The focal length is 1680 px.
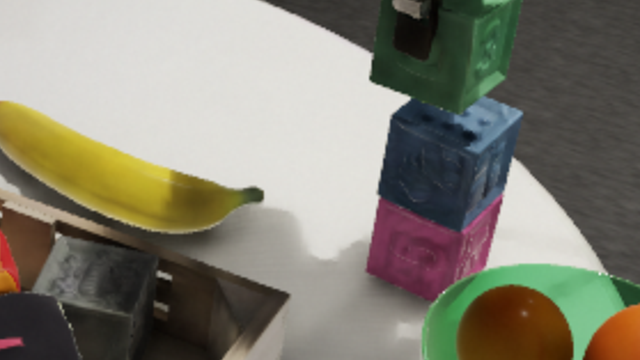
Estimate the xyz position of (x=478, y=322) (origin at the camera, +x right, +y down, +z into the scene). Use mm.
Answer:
(76, 68, 812)

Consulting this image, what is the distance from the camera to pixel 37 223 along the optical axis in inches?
34.69

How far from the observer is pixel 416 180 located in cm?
92.1

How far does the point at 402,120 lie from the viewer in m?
0.909

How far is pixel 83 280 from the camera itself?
83.7cm

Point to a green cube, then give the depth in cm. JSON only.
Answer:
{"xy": [455, 79], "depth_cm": 85.6}

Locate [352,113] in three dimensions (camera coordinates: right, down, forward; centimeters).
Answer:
(2.1, -4.4, 111.6)

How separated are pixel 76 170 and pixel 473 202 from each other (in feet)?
0.746

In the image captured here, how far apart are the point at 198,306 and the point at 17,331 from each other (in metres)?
0.143

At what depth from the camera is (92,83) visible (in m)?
1.101

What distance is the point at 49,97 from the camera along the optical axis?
1080 mm

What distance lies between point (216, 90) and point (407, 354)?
279mm

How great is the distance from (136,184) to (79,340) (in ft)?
0.487

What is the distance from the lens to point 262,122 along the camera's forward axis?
3.579 feet

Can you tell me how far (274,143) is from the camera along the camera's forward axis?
3.518 feet
